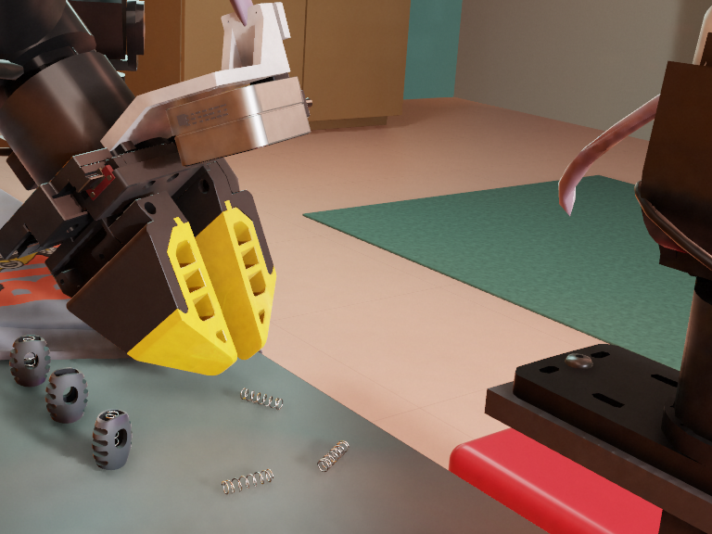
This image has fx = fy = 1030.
which of the dark grey housing @ (x=102, y=435) and pixel (x=68, y=11) does the camera see from farther away pixel (x=68, y=11)
Depth of pixel (x=129, y=380) from the viewer (cm)? about 45.3 cm
From where this photo was taken, how far away is pixel (x=163, y=464) (cm)? about 38.5 cm
Say how far the dark grey housing @ (x=102, y=435) is from pixel (x=129, y=380). (Unit: cm) about 8.5 cm
the depth at pixel (x=288, y=349) (cm)? about 169.2 cm
